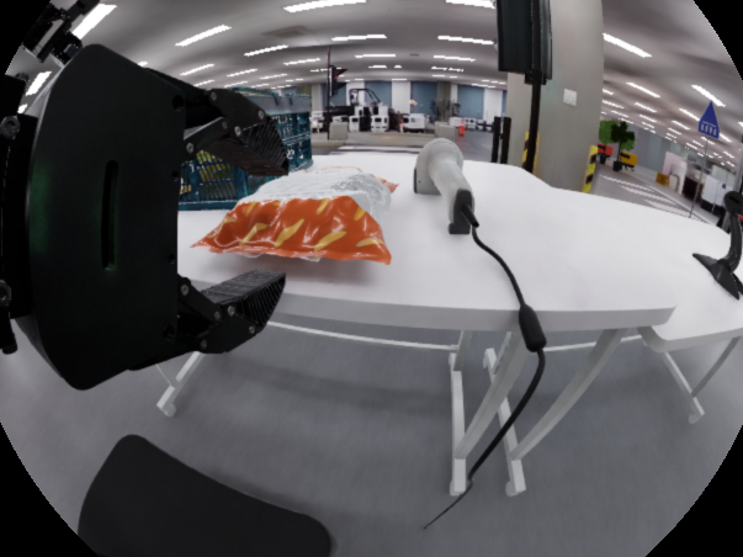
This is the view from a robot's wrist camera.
Comparing distances from the fingertips to the light grey barcode scanner seen at (434, 164) and to the orange snack bag seen at (308, 231), the shorter one belongs to the orange snack bag.
Compared with the fingertips, the spot at pixel (484, 186) sits off to the side by 9.1 inches right.
Depth-wise, along the approach, the spot at pixel (484, 186) lies in front of the fingers by 12.0 inches.
